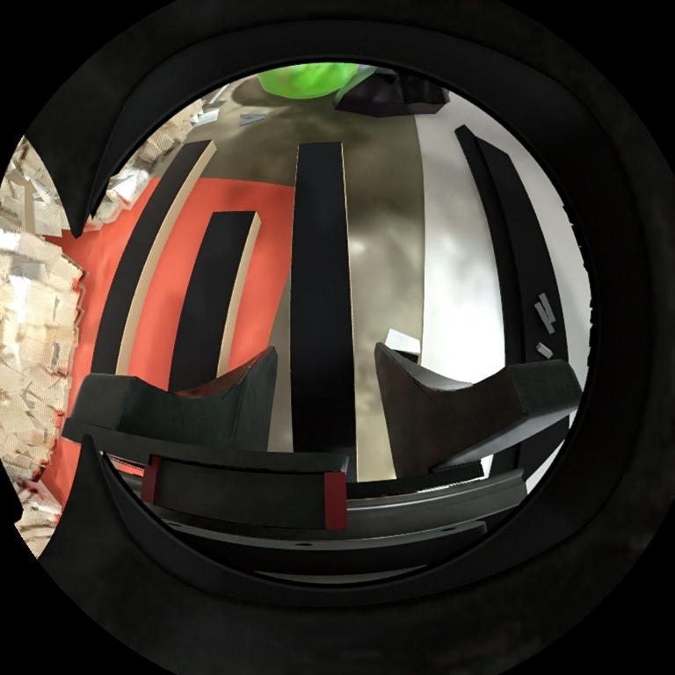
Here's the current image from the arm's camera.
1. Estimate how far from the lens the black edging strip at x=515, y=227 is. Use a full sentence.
The z-distance from the camera to the black edging strip at x=515, y=227 is 177 mm.
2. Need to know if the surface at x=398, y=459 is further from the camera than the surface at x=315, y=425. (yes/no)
no
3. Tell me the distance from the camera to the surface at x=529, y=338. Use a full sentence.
From the lens, the surface at x=529, y=338 is about 160 mm away.
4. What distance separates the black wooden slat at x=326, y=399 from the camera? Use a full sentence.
Seen from the camera, the black wooden slat at x=326, y=399 lies at a depth of 151 mm.
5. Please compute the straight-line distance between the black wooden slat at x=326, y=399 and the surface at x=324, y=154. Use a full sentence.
The actual distance between the black wooden slat at x=326, y=399 and the surface at x=324, y=154 is close to 199 mm.
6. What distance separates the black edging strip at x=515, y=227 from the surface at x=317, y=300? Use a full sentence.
As the crow flies, the black edging strip at x=515, y=227 to the surface at x=317, y=300 is 188 mm.
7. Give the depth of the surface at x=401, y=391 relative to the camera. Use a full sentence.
The camera sees the surface at x=401, y=391 at a depth of 102 mm.
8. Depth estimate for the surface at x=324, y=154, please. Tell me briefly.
The surface at x=324, y=154 sits 184 mm from the camera.
